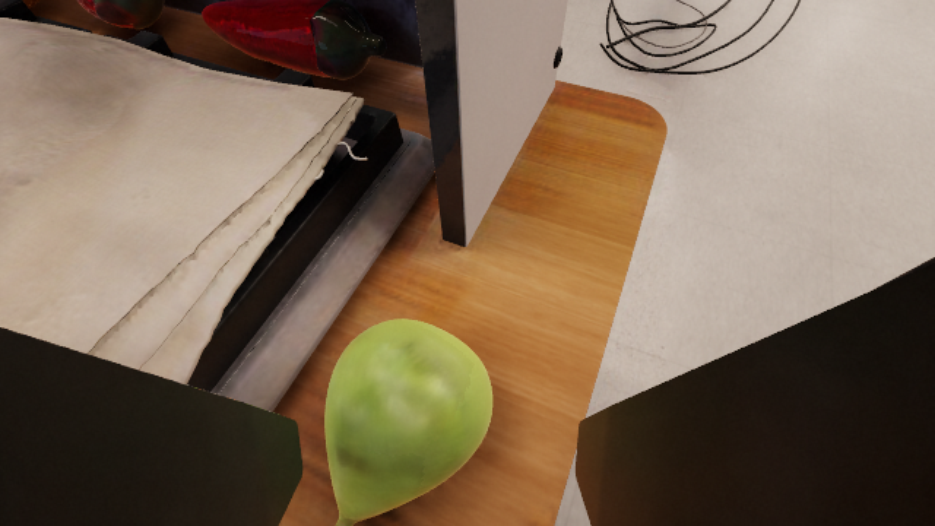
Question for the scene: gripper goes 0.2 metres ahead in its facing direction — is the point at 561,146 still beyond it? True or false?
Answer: false
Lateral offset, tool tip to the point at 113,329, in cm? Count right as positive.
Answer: -6.8
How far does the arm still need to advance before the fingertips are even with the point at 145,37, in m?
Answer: 0.109
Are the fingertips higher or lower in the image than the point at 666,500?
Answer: higher
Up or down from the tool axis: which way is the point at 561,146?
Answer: up
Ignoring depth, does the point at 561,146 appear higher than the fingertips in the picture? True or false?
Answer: true
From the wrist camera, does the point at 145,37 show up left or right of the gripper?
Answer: left
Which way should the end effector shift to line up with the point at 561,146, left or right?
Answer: right
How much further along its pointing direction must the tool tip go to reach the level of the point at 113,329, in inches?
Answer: 0.6
